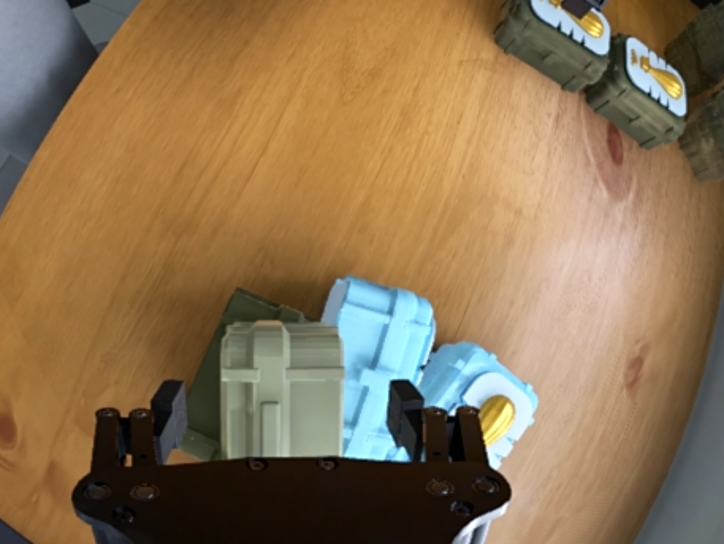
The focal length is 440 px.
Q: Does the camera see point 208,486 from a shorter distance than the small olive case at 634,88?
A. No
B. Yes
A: B
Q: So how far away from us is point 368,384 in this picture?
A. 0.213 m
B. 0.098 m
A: A
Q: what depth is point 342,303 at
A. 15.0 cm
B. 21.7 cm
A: B
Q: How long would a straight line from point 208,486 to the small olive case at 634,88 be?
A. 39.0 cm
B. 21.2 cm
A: A
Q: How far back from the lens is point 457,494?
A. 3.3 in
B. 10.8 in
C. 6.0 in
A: A
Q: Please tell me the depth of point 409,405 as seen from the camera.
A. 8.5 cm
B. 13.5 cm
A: B
